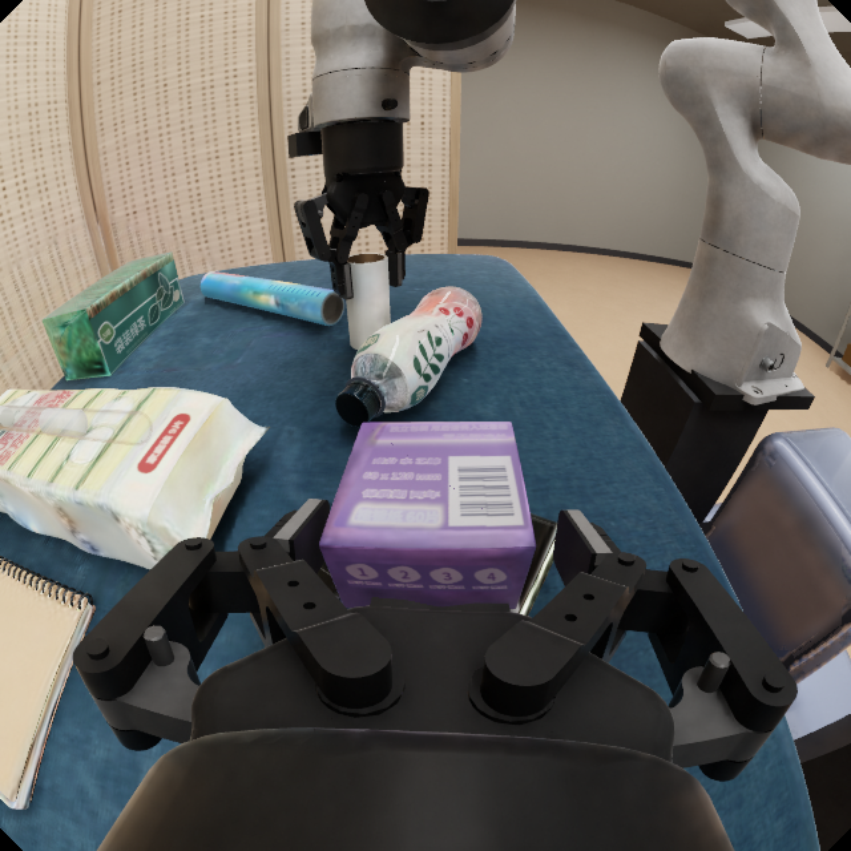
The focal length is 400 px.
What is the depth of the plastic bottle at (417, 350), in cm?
33.3
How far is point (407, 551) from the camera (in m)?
0.123
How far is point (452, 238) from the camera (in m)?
1.143
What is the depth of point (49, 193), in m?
0.526
